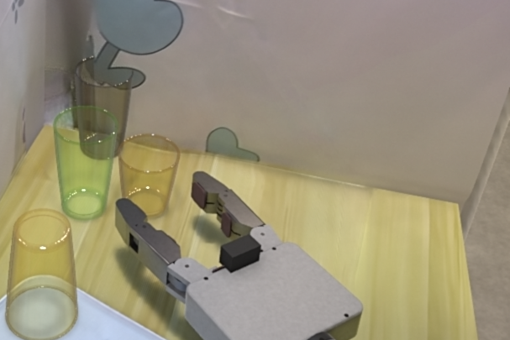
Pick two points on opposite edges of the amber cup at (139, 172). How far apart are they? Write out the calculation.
Real size: about 7.5 cm
Opposite edges: (119, 168), (174, 181)
Apparent size = sqrt((174 - 119)^2 + (181 - 168)^2) = 57 px
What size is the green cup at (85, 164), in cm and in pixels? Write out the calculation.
Real size: about 15.3 cm
Opposite edges: (85, 105), (85, 220)
Apparent size = 220 - 105 = 115 px
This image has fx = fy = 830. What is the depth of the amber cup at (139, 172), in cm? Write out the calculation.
Depth = focal length * real size / apparent size = 830 * 7.5 / 57 = 109.2 cm
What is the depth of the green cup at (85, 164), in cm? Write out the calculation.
Depth = focal length * real size / apparent size = 830 * 15.3 / 115 = 110.4 cm
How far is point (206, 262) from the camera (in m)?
1.060
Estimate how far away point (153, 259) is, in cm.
94.2
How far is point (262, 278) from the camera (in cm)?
90.5
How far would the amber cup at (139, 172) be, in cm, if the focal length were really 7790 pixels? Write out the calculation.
Depth = focal length * real size / apparent size = 7790 * 7.5 / 57 = 1025.0 cm
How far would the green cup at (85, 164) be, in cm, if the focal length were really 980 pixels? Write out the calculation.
Depth = focal length * real size / apparent size = 980 * 15.3 / 115 = 130.4 cm
